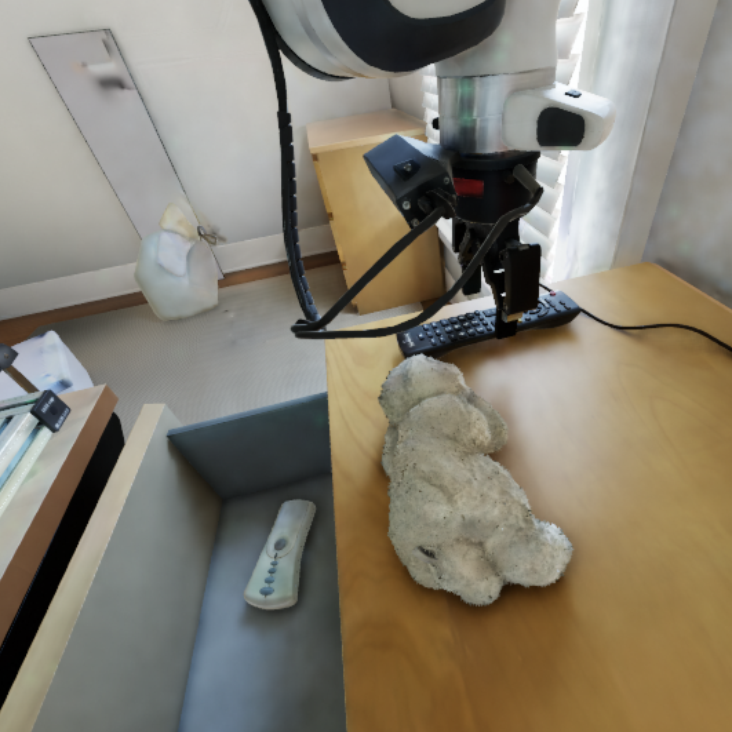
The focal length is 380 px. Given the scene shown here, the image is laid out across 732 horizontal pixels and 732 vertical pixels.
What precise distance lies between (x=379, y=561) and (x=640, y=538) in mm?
180

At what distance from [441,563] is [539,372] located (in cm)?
22.3

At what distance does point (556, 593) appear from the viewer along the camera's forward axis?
0.224m

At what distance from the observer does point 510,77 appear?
0.226 metres

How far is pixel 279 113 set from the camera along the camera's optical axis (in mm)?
306

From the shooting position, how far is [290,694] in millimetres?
423

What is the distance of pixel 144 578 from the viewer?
436 mm

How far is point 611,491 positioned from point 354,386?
10.02 inches

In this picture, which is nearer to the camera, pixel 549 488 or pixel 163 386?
pixel 549 488

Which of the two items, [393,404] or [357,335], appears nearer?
[357,335]

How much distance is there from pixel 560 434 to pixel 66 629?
0.430 metres

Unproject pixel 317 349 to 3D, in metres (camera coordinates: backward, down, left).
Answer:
(-1.772, -0.082, 0.179)

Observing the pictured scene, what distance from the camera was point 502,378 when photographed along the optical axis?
368 millimetres

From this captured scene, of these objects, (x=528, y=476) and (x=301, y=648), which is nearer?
(x=528, y=476)

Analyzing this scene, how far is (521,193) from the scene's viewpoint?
0.925ft

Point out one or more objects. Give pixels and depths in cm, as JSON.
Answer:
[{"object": "bag", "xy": [170, 248], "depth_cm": 201.3}, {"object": "white plush toy", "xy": [429, 403], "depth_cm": 28.0}, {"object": "white remote control", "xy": [281, 556], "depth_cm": 50.0}]

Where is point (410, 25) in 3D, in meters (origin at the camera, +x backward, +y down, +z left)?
(-0.185, -0.174, -0.026)

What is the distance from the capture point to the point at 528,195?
28.7cm
